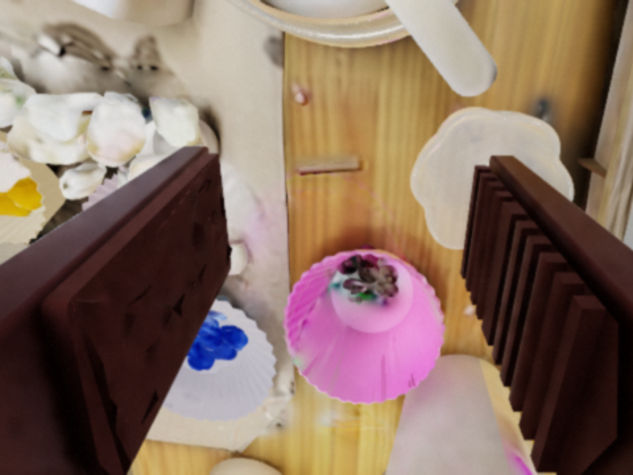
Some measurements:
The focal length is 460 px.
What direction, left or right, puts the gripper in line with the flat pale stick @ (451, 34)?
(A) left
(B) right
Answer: B
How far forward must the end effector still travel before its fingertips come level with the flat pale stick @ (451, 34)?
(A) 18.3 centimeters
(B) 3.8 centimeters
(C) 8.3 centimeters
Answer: B
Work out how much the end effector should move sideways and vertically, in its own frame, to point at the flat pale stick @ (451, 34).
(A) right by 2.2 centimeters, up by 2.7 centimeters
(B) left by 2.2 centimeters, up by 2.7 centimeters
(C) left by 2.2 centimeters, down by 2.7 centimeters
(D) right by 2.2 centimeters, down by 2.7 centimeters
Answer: A
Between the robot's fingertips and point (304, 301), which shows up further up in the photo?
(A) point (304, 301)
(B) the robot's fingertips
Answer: B
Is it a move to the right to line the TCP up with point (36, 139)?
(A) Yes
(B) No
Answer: B
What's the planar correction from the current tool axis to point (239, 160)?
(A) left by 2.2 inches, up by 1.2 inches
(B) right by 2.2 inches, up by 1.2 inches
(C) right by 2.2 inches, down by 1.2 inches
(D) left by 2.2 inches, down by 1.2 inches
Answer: D
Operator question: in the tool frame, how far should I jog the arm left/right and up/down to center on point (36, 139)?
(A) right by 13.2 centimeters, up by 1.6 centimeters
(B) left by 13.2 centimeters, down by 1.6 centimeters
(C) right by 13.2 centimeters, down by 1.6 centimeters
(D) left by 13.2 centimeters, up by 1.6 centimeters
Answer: B
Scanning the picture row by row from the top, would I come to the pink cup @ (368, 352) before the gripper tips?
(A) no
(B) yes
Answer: A
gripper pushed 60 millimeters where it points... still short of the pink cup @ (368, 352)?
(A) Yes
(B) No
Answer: A
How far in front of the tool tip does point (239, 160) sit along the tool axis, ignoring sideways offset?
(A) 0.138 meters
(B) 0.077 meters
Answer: A
